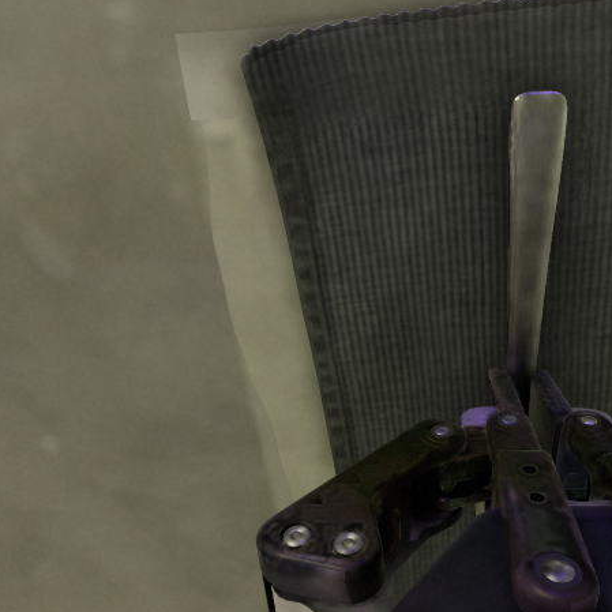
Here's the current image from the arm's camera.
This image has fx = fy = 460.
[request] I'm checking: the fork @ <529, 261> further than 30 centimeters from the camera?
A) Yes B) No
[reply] B)
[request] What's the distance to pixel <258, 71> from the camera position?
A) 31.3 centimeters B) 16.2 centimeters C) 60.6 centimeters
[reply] B)
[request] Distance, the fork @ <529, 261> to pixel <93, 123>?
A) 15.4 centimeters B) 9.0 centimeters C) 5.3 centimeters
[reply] A)
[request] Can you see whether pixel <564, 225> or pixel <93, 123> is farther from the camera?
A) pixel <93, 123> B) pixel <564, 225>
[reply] A)
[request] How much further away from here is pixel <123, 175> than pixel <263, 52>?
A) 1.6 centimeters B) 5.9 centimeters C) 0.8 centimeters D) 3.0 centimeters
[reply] D)
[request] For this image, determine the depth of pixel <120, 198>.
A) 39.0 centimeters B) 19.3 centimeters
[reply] B)
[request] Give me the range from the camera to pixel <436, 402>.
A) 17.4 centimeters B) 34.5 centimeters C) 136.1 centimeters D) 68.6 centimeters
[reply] A)
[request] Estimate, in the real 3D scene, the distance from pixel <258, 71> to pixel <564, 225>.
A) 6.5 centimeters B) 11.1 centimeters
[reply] B)
